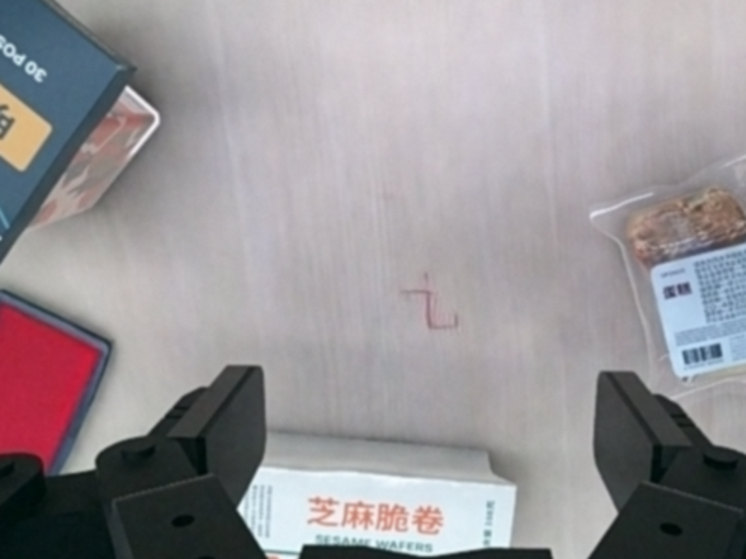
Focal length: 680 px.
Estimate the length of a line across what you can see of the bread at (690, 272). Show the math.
Physical span ~ 13.4 cm
Edges: (675, 184), (713, 396)
Span in the image = sqrt((713 - 675)**2 + (396 - 184)**2) = 215 px
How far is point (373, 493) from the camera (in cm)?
40.5
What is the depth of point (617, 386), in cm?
13.6
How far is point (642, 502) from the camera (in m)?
0.083
